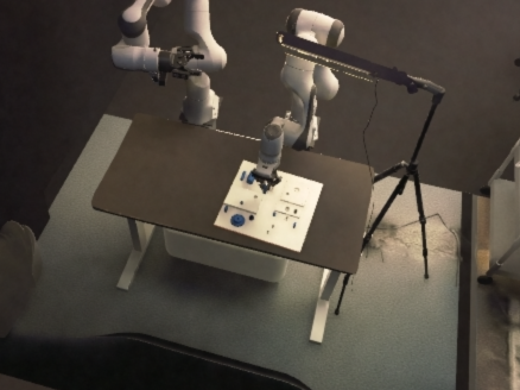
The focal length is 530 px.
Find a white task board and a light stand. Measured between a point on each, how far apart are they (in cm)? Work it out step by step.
White task board: at (278, 230), depth ≈ 226.2 cm
Light stand: at (308, 45), depth ≈ 173.2 cm
Offset in the image plane ≈ 59.5 cm
Depth offset = 226.2 − 173.2 = 53.0 cm
Total distance = √(offset in the image plane² + depth offset²) = √(59.5² + 53.0²) = 79.7 cm
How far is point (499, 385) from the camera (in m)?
2.787
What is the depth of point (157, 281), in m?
3.073
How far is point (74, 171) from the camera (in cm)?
349.0
